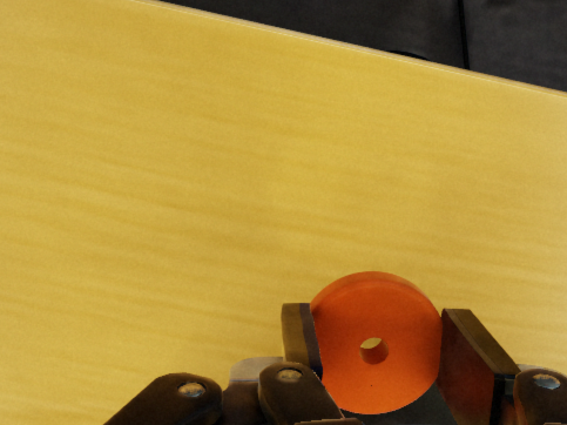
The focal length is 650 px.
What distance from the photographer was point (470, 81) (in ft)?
0.732

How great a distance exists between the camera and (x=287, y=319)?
15.7 cm

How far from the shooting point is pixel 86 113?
0.726ft

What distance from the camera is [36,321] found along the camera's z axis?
242 mm

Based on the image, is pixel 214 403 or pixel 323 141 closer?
pixel 214 403

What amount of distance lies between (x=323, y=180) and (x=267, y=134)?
26 mm

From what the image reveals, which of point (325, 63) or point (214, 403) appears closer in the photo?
point (214, 403)

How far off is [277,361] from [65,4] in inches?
5.56

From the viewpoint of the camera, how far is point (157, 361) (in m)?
0.248

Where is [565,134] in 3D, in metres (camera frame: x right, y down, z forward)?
(0.097, -0.027, 0.230)

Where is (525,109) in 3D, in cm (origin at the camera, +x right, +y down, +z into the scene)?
(8.3, -3.5, 22.7)

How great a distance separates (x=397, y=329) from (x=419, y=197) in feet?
0.259

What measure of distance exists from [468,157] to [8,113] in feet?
0.523

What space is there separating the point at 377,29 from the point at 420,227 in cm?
101.4

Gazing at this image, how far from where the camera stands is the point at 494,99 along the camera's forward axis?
225 millimetres

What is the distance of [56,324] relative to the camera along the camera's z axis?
242mm

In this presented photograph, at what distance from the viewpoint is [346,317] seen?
164 millimetres

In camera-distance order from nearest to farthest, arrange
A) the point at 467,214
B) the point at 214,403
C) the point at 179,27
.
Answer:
the point at 214,403 < the point at 179,27 < the point at 467,214

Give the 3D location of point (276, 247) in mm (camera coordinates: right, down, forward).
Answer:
(-3, 13, 237)

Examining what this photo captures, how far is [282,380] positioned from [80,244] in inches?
5.41

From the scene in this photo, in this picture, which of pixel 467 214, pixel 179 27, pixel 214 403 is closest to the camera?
pixel 214 403

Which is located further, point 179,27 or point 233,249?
point 233,249

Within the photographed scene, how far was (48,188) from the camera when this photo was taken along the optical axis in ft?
0.748
